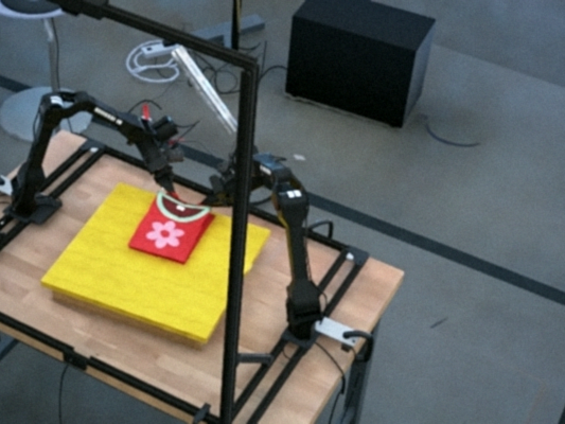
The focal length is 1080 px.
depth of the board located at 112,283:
9.5 feet
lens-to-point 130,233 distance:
10.0 feet
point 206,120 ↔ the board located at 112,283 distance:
6.7 feet
